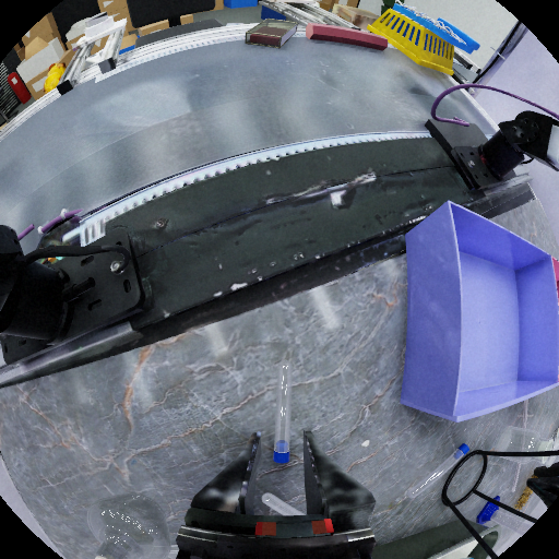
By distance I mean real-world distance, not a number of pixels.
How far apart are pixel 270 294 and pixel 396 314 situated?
0.12m

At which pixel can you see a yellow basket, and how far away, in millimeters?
[411, 52], 362 millimeters

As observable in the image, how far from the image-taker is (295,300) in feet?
0.65

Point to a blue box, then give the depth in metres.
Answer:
[503,307], 0.222 metres

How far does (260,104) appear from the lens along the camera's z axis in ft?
0.82

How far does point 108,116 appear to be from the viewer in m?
0.23

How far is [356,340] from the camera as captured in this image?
0.640 ft

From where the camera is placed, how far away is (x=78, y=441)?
0.14 metres

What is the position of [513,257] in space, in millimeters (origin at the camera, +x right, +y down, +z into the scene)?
(297, -28, 206)

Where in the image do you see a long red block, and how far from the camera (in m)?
(331,30), 0.305 m

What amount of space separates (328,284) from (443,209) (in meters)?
0.12

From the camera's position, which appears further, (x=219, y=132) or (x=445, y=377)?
(x=219, y=132)

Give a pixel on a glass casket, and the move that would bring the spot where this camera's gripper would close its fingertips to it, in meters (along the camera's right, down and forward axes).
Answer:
(266, 37), offset (-0.025, -0.554, 0.138)

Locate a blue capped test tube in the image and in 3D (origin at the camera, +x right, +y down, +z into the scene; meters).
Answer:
(282, 406), at (0.002, 0.095, 0.165)

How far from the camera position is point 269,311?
0.19 m

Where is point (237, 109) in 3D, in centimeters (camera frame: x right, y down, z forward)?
(-5.1, -20.7, 24.3)

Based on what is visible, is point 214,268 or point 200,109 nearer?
point 214,268

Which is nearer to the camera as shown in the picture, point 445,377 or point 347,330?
point 445,377

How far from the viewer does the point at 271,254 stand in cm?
20.4

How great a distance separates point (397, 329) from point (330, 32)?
0.57 meters

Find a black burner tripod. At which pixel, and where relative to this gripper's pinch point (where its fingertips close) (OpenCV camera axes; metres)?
(443, 497), offset (0.188, 0.131, 0.008)

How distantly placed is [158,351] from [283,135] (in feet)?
0.81

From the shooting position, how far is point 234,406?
0.564ft
